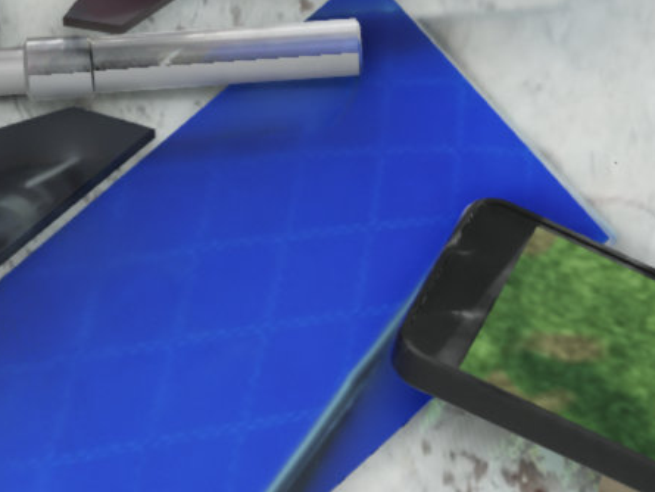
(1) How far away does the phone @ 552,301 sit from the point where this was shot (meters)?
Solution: It's about 1.40 meters away.
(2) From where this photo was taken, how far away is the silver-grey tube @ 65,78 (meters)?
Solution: Depth: 1.43 meters.
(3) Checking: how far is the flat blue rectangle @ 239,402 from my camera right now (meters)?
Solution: The camera is 1.42 meters from the flat blue rectangle @ 239,402.
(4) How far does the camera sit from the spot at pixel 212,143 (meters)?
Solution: Around 1.44 meters.
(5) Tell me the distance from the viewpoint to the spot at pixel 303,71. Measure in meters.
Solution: I'd estimate 1.44 meters.
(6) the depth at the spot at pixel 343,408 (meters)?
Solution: 1.42 meters or so.
